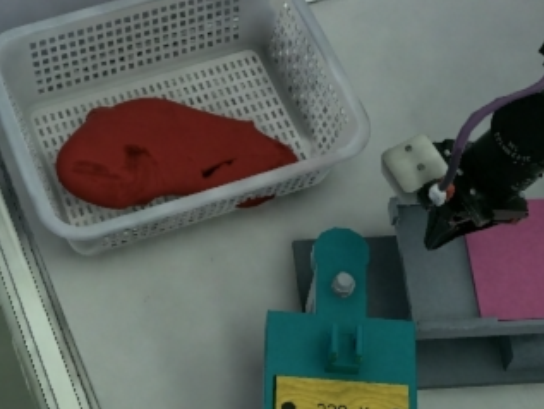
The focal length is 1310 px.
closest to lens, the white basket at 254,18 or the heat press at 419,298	heat press
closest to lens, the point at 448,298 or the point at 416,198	point at 416,198
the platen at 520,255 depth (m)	1.27
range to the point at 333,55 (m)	1.38
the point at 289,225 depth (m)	1.39
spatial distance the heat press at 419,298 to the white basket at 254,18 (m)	0.41
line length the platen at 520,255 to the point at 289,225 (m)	0.25
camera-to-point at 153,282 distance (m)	1.34
